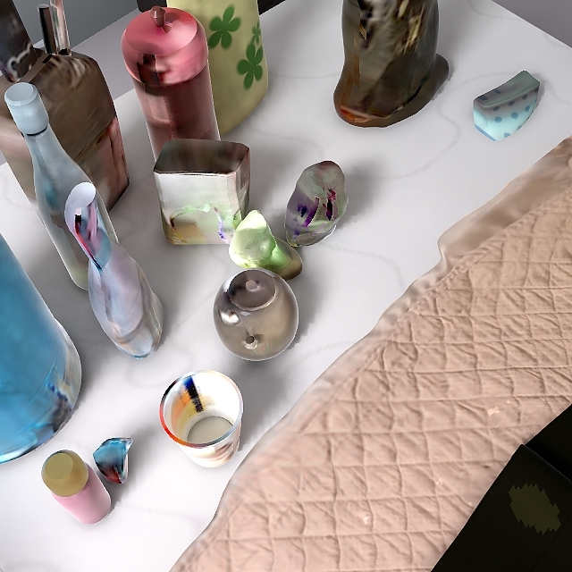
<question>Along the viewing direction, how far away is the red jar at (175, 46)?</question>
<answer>I'd say 759 millimeters.</answer>
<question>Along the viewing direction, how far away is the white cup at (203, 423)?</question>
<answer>I'd say 746 millimeters.</answer>
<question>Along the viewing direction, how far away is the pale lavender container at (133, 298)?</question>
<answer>I'd say 738 millimeters.</answer>
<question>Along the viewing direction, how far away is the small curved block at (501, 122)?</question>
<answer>I'd say 940 millimeters.</answer>
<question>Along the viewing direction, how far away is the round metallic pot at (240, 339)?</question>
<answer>I'd say 742 millimeters.</answer>
